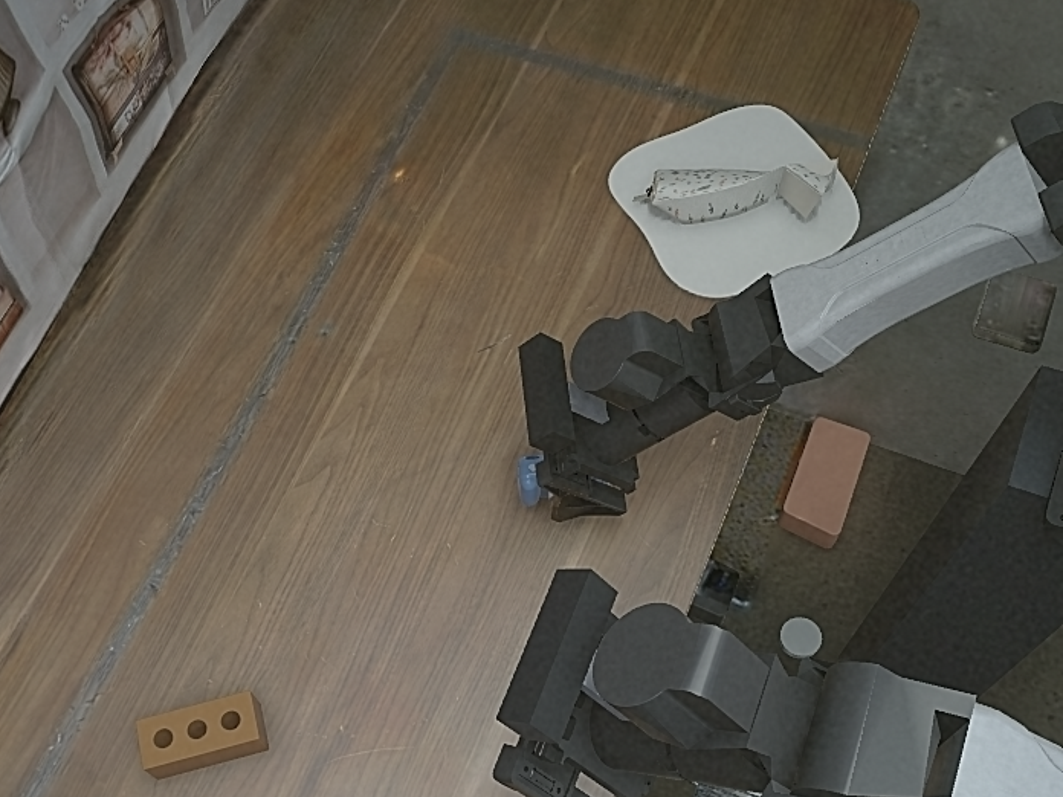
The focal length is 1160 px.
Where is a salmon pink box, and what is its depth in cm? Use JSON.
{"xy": [833, 449], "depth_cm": 199.7}
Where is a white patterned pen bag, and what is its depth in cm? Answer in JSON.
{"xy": [747, 187], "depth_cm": 116.8}
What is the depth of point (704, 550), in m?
1.061
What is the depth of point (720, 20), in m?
1.320
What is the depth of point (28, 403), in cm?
116.9
